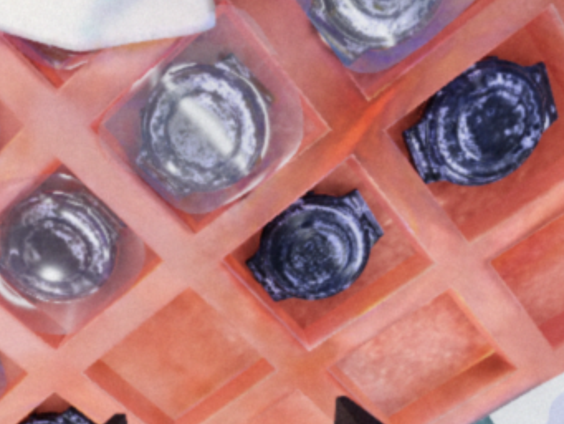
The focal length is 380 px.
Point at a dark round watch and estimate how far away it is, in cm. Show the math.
Pixel: (305, 249)
Edge pixels: (264, 288), (368, 208)
Size in pixels = √((368 - 264)² + (288 - 208)²) = 131 px
Actual size ≈ 5.5 cm
Depth = focal length · actual size / size in pixels = 380 · 5.5 / 131 = 16.0 cm
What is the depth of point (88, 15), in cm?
11.9
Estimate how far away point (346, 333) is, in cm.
16.5
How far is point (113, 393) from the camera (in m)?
0.17
